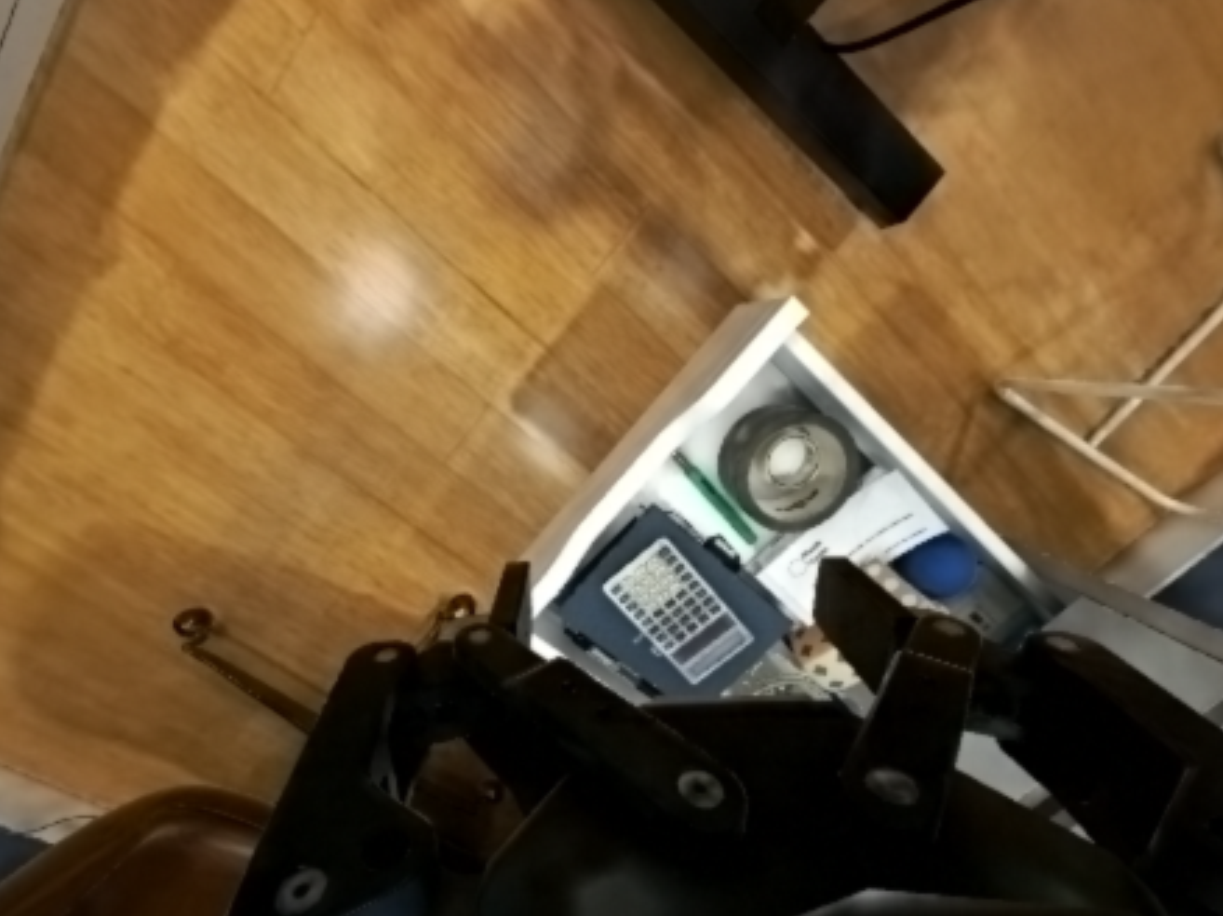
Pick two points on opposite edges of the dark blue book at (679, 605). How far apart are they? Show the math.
Real size ≈ 12.9 cm
Edge pixels: (625, 665), (720, 560)
Size in the image = sqrt((720 - 625)^2 + (665 - 560)^2) = 142 px
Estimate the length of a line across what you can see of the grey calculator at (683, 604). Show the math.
Real size ≈ 6.9 cm
Edge pixels: (648, 636), (708, 584)
Size in the image = sqrt((708 - 648)^2 + (636 - 584)^2) = 79 px
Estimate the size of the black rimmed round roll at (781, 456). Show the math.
Real size ≈ 10.8 cm
Edge pixels: (741, 416), (837, 512)
Size in the image = sqrt((837 - 741)^2 + (512 - 416)^2) = 136 px
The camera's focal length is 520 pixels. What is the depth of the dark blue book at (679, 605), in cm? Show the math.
Distance = focal length * real size / size in the image = 520 * 12.9 / 142 = 47.2 cm
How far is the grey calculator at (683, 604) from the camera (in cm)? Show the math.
Distance = focal length * real size / size in the image = 520 * 6.9 / 79 = 45.4 cm
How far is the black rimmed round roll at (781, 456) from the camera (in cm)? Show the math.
Distance = focal length * real size / size in the image = 520 * 10.8 / 136 = 41.3 cm
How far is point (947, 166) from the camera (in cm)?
82.4
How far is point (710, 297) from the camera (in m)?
0.874
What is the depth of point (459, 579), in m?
1.028
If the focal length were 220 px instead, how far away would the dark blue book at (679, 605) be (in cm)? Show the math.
Distance = focal length * real size / size in the image = 220 * 12.9 / 142 = 20.0 cm
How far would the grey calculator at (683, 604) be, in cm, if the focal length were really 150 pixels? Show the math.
Distance = focal length * real size / size in the image = 150 * 6.9 / 79 = 13.1 cm
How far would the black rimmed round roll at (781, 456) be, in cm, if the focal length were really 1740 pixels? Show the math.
Distance = focal length * real size / size in the image = 1740 * 10.8 / 136 = 138.2 cm
